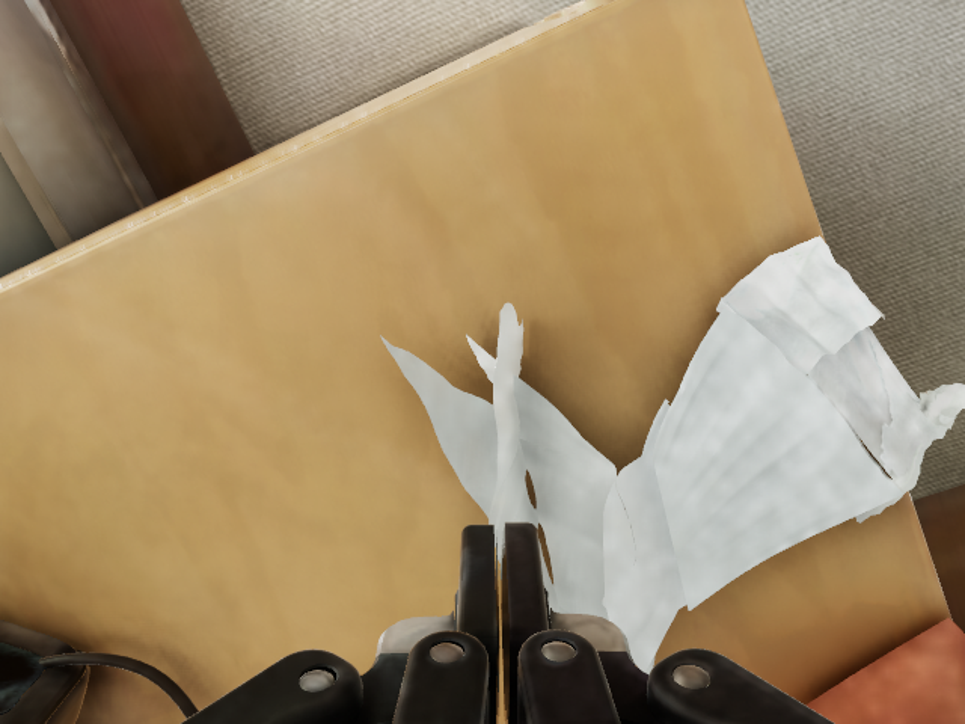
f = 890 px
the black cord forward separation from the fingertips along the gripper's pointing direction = 5.3 cm
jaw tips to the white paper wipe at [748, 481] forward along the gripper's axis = 4.2 cm
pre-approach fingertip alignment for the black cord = left: 9.2 cm, then down: 7.1 cm
